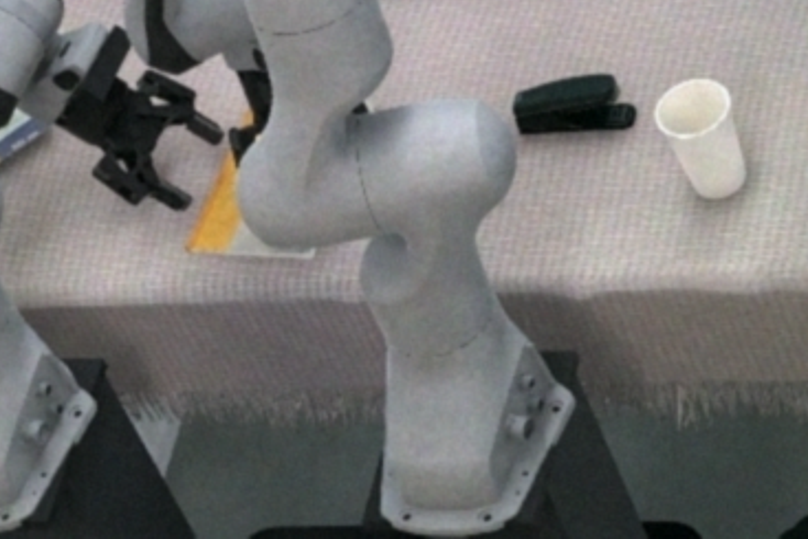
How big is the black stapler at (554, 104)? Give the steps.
Physical span ~ 10.4 cm
Opposite edges: (513, 107), (613, 101)
Span in the image = sqrt((613 - 513)**2 + (107 - 101)**2) = 100 px
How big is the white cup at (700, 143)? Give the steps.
Physical span ~ 11.7 cm
Opposite edges: (687, 81), (712, 197)
Span in the image = sqrt((712 - 687)**2 + (197 - 81)**2) = 119 px
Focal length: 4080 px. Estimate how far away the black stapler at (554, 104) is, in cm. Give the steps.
Distance = focal length * physical span / span in the image = 4080 * 10.4 / 100 = 424.3 cm
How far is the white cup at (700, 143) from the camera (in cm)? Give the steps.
Distance = focal length * physical span / span in the image = 4080 * 11.7 / 119 = 401.1 cm
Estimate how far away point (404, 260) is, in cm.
368.6
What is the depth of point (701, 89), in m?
3.939
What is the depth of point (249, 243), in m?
4.128
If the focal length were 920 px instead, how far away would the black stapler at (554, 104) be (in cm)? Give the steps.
Distance = focal length * physical span / span in the image = 920 * 10.4 / 100 = 95.7 cm
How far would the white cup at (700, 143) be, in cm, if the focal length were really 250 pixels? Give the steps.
Distance = focal length * physical span / span in the image = 250 * 11.7 / 119 = 24.6 cm
